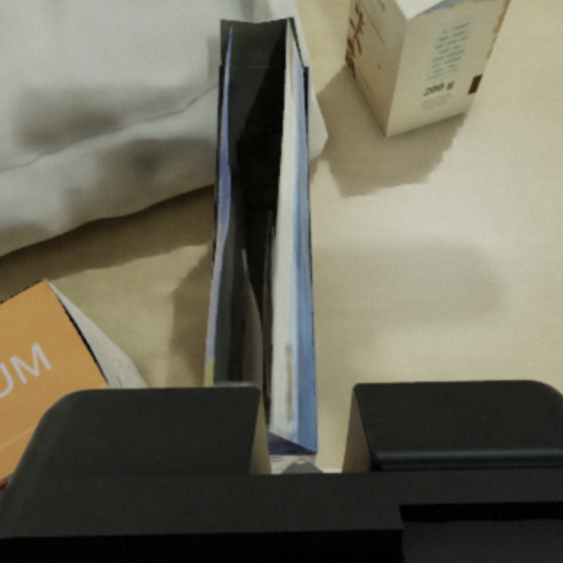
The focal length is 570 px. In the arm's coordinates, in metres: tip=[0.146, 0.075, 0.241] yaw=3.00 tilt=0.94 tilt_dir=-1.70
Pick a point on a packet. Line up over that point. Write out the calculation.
Packet: pixel (247, 309)
Spot straight below the gripper: (304, 497)
Gap right in the picture ≈ -0.024 m
Gap up in the picture ≈ 0.085 m
Picture right, in the arm's axes = (cos(yaw), sin(yaw)) = (cos(3.00), sin(3.00)) = (-0.990, 0.141)
Picture up, in the arm's axes = (-sin(yaw), cos(yaw)) = (-0.141, -0.990)
Move = gap right · picture right + gap up · picture up = -0.024 · (-0.990, 0.141) + 0.085 · (-0.141, -0.990) = (0.012, -0.088) m
New position = tip + move = (0.146, 0.075) + (0.012, -0.088) = (0.158, -0.013) m
Length of the move = √(0.012² + (-0.088)²) = 0.089 m
Lined up before the move (within 0.02 m)? 0.089 ≥ 0.02, so no
